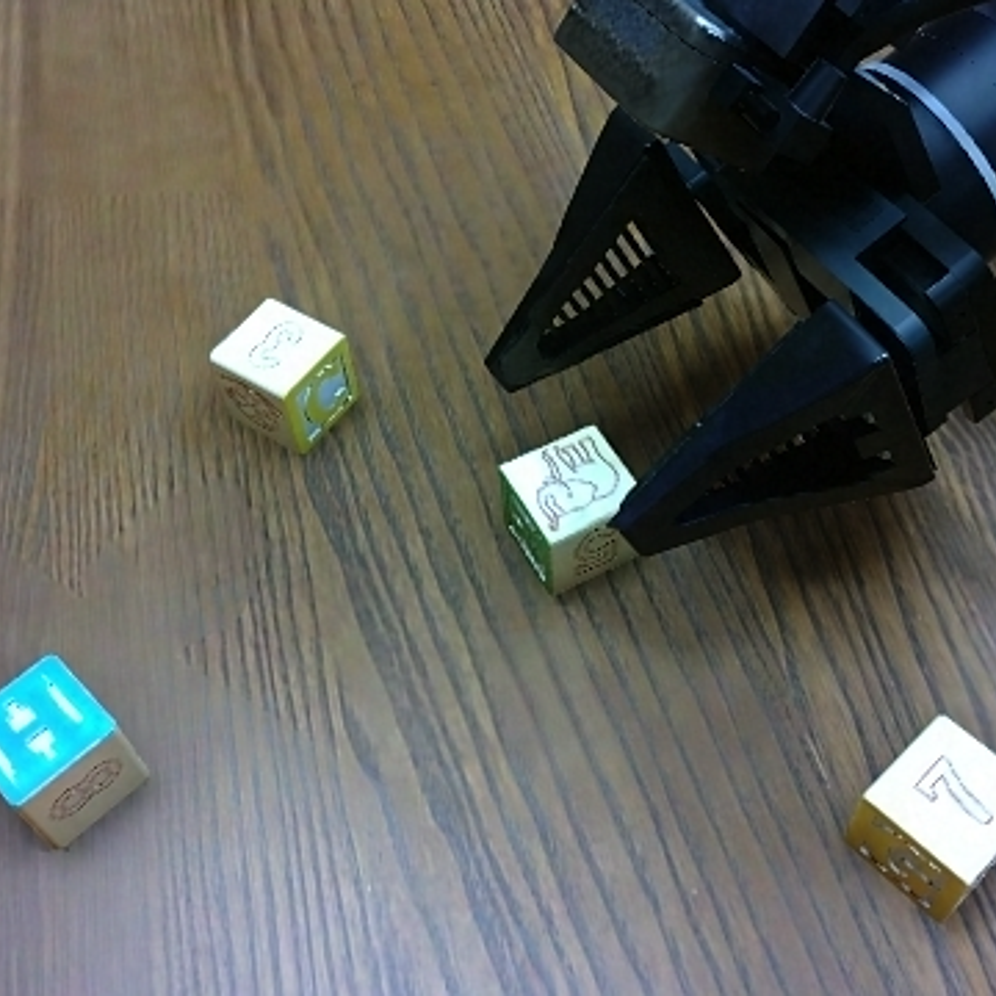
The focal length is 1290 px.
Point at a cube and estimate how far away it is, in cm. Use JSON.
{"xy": [551, 529], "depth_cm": 34.3}
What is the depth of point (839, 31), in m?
0.248
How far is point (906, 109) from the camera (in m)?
0.265
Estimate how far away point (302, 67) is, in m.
0.516
